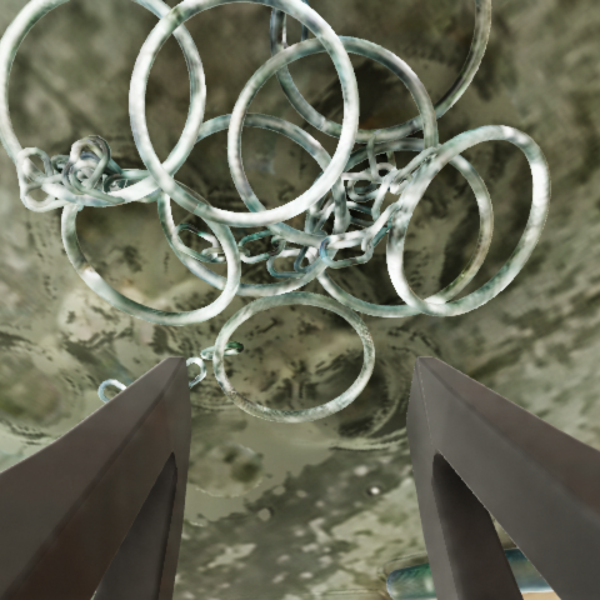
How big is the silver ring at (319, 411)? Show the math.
Real size ~ 2.7 cm
Opposite edges: (227, 397), (359, 317)
Size in the image = sqrt((359 - 227)**2 + (397 - 317)**2) = 154 px
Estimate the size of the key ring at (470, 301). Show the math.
Real size ~ 2.6 cm
Opposite edges: (393, 284), (533, 141)
Size in the image = sqrt((533 - 393)**2 + (284 - 141)**2) = 200 px
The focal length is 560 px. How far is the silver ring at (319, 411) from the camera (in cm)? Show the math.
Depth = focal length * real size / size in the image = 560 * 2.7 / 154 = 9.8 cm
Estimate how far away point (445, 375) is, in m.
0.07
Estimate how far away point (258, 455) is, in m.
0.11
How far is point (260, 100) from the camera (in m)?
0.08
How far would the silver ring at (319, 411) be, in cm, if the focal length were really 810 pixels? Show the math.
Depth = focal length * real size / size in the image = 810 * 2.7 / 154 = 14.2 cm
